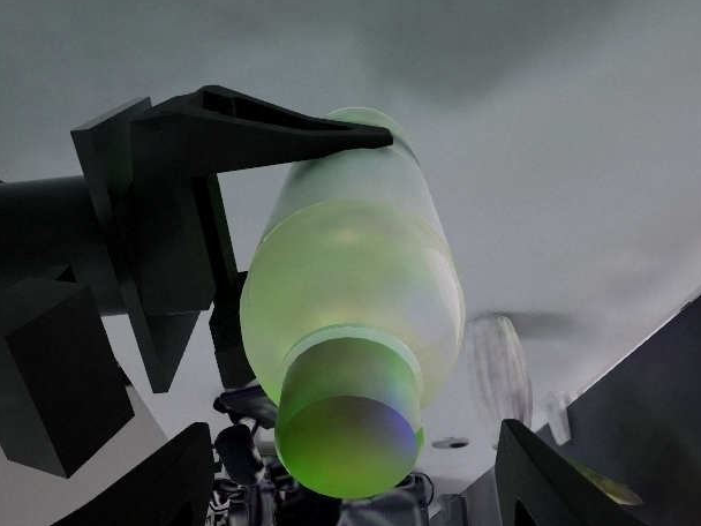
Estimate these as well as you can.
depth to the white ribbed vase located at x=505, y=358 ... 54 cm
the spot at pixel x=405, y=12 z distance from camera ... 29 cm
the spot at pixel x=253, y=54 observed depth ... 31 cm
